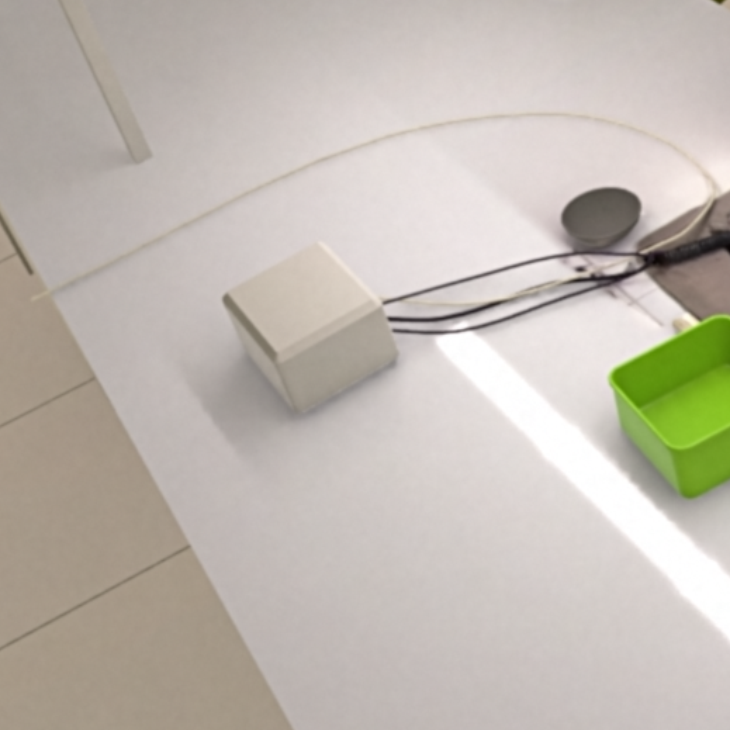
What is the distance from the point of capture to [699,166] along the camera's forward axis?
165.4cm

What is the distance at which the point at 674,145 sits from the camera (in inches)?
66.79

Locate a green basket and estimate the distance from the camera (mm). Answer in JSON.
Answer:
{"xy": [716, 384], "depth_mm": 1397}

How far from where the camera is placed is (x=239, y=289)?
158.0 centimetres

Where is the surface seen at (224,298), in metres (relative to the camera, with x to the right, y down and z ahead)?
(-0.151, -0.071, 1.584)

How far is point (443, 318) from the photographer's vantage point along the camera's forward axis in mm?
1576

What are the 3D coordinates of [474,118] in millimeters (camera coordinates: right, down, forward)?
(140, -312, 1854)

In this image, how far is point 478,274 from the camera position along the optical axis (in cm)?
160.0

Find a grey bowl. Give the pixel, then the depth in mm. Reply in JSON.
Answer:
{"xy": [597, 217], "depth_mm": 1636}

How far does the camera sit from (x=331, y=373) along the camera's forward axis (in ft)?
4.986

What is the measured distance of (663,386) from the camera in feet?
4.586

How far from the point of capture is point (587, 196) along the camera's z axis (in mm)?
1639
